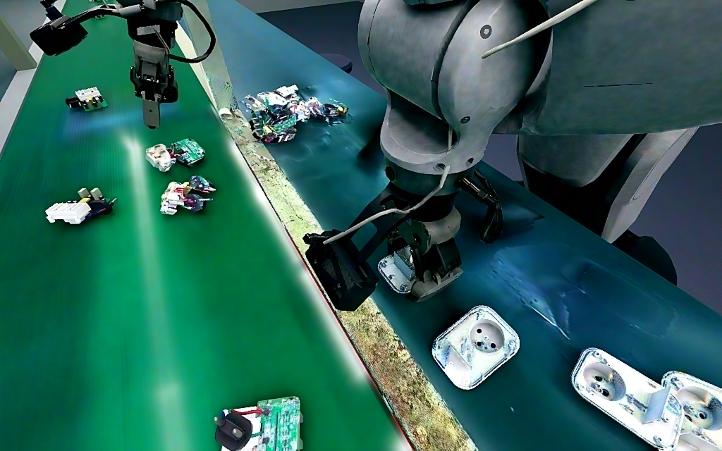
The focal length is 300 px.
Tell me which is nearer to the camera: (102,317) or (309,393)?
(309,393)

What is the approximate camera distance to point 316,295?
379mm

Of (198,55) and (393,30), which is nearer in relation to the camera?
(393,30)

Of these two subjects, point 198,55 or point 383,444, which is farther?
point 198,55

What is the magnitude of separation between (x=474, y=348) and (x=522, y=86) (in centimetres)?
25.0

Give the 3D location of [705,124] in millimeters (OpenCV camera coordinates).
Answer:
(167, -49, 147)

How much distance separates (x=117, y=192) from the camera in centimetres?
52.0

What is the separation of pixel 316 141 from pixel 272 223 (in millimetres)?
241

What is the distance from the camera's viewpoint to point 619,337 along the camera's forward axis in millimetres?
337

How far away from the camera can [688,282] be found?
125.5 centimetres

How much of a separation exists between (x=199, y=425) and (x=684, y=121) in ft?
1.345

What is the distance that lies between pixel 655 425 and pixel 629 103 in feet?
0.939

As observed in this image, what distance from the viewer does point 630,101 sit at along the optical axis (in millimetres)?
143

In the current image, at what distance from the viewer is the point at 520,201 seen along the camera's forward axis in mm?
498

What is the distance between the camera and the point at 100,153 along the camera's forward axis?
0.605 meters

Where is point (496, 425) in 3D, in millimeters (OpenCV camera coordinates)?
(125, 184, 280)

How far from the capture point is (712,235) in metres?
1.437
